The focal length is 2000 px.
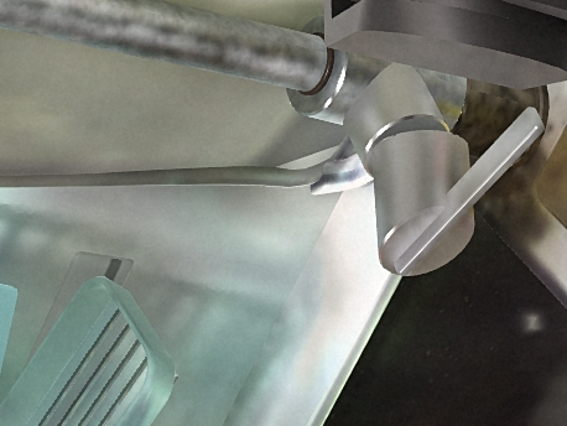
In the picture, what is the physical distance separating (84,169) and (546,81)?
1.890 feet

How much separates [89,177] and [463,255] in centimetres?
18.2

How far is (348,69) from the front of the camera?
805 millimetres

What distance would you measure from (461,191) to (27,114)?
0.188m

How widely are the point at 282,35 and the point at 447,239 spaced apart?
10.5 cm

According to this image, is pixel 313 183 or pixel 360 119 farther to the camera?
pixel 313 183

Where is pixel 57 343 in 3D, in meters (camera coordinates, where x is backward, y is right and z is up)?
(-0.946, -0.107, -0.062)

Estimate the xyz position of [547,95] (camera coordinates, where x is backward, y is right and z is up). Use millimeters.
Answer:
(-864, 115, 51)

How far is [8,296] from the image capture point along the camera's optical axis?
2.969 feet

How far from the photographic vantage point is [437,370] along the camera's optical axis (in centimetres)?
97.1

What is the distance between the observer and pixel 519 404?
1.006m

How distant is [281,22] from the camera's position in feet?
2.809

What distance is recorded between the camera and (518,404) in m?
1.005

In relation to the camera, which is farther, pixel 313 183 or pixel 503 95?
pixel 313 183

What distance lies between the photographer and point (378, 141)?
2.628ft

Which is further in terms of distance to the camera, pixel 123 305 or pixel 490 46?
pixel 123 305

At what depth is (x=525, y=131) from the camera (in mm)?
749
